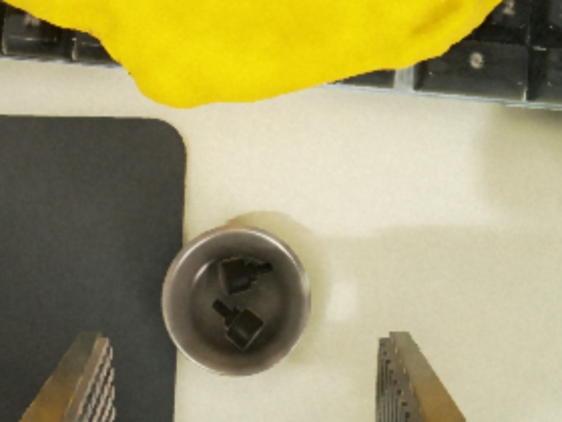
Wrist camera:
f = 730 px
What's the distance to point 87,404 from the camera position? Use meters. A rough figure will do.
0.15 meters
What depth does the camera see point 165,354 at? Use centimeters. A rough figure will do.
23 centimeters
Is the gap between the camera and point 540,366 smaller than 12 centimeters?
no
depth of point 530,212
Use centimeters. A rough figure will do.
25 centimeters
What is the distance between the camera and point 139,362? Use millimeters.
229 millimeters
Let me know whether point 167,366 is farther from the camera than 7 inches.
yes
